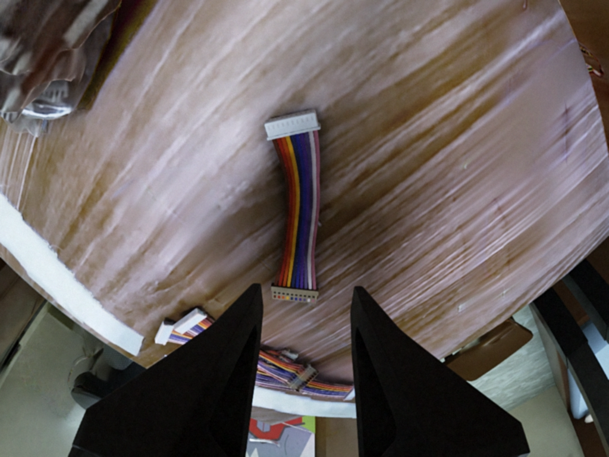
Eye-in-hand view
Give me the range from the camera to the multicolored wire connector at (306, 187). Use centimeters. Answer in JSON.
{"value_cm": 13.5}
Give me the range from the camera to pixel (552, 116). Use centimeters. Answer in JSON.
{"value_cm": 11.1}
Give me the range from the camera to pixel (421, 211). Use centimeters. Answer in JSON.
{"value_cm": 14.5}
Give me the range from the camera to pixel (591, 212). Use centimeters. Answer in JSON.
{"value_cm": 14.0}
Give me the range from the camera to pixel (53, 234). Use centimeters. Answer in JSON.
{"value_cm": 15.7}
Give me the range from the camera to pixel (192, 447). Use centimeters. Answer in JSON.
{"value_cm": 4.2}
